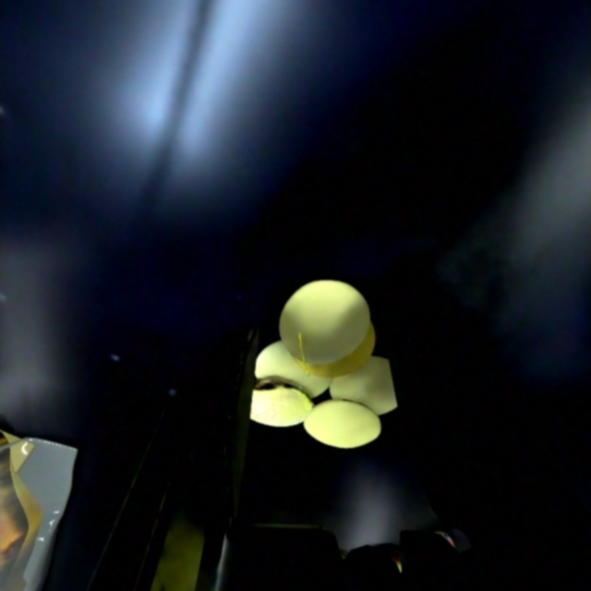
Is the surface at (504, 138) positioned less than 18 centimetres from the arm's fingertips? Reply YES or NO.
YES
Gripper aimed at the surface at (350, 391), within 3 centimetres? Reply YES or NO.
NO
What move in the plane at right angles to the fingers makes the tool tip face the surface at (284, 202) head-on? No need to be exact. Don't use digits.
One centimetre to the left, then four centimetres up
Would the surface at (284, 202) remain out ahead of the end effector after it moves 4 centimetres forward? Reply YES or NO.
NO
What depth does the camera see the surface at (350, 391) at? No need to be exact. Don't use digits.
Fourteen centimetres
